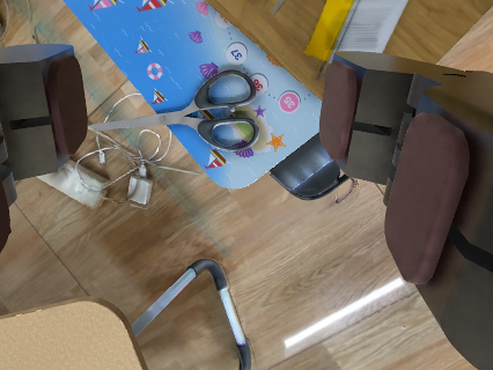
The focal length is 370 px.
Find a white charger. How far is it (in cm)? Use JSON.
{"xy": [142, 191], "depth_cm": 70.2}
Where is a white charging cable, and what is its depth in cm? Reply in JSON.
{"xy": [142, 169], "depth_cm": 70.1}
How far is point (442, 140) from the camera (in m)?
0.059
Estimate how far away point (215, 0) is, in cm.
33.6
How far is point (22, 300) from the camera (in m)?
0.852
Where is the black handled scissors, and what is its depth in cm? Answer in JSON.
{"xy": [166, 118], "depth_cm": 37.5}
